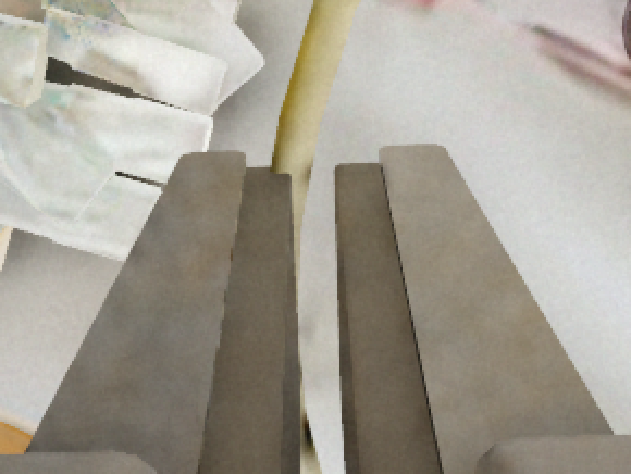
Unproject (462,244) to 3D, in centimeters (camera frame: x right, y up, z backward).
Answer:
(0.8, 0.0, -6.5)

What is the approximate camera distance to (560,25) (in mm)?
190

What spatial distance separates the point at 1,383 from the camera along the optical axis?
209 millimetres

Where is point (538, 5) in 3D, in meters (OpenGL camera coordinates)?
(0.034, 0.035, -0.189)

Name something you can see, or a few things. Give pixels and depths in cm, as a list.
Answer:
- thin yellowish cable (303, 107): 7.8 cm

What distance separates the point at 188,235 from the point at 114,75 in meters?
0.119

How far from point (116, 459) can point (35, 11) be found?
16.8cm

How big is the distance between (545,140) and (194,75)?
0.056m

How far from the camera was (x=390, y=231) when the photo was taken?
6.9cm

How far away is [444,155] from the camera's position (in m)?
0.080

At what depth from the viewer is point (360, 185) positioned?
77 mm

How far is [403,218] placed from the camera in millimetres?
69

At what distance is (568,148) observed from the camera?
0.195 m

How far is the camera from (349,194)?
0.075 meters

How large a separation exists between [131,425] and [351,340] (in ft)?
0.040
